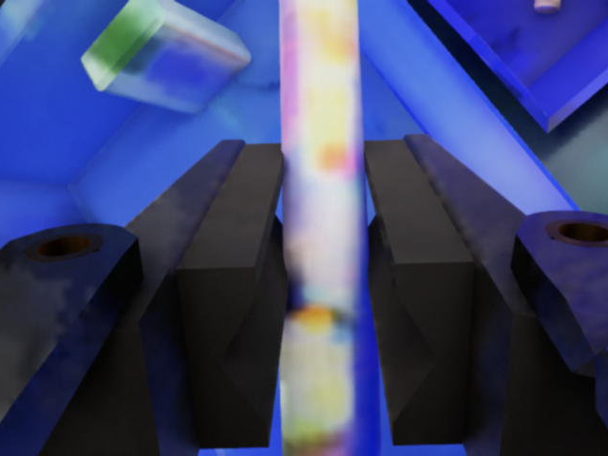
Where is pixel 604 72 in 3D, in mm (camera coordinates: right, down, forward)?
(81, -42, 157)

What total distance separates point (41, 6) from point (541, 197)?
0.544 feet

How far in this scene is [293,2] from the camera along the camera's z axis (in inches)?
3.74

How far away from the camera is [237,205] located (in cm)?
7.4

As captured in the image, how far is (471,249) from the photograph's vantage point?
2.25 inches

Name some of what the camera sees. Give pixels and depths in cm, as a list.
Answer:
- small rectangular block (197,51): 21.3 cm

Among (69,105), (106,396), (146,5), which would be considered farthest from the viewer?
(69,105)

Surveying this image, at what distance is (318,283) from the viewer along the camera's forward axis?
9.5 cm

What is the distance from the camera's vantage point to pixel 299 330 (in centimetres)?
9.5

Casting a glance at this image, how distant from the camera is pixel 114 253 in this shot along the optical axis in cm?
4.6

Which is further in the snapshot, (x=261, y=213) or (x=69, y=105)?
(x=69, y=105)

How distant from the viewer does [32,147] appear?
248mm

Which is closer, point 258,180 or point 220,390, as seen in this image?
point 220,390

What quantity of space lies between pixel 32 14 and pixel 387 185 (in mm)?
166

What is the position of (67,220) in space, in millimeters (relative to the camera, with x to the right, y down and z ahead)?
(-106, -3, 269)

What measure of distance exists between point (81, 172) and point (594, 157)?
0.22 metres

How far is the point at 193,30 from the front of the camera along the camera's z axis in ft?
0.67

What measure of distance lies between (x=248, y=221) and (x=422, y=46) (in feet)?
0.28
